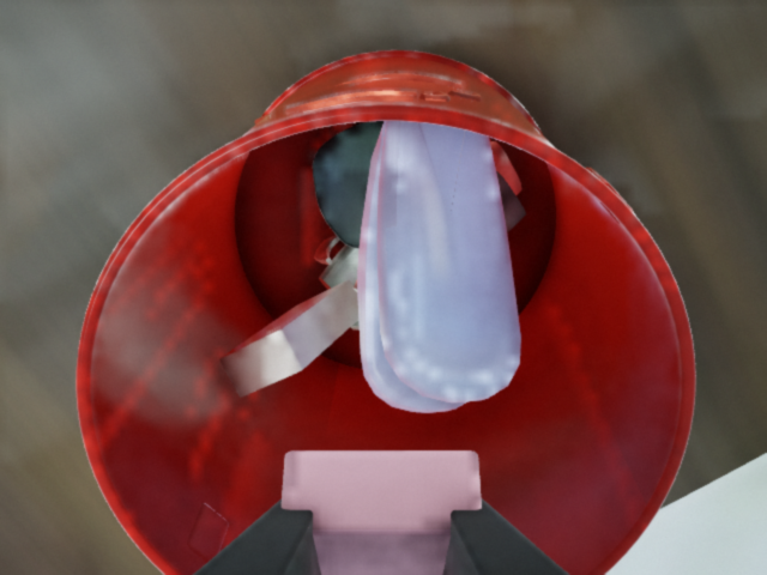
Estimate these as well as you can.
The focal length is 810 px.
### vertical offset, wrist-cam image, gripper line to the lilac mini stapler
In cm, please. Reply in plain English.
0.1 centimetres up.

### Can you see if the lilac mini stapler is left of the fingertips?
No

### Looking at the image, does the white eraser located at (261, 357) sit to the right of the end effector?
No

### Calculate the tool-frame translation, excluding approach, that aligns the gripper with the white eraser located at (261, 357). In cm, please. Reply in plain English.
Move 2.8 centimetres left and 1.8 centimetres down.

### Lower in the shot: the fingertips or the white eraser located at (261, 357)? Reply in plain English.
In the shot, the fingertips appear lower than the white eraser located at (261, 357).

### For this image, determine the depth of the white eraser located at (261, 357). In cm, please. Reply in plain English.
18.6 centimetres from the camera.

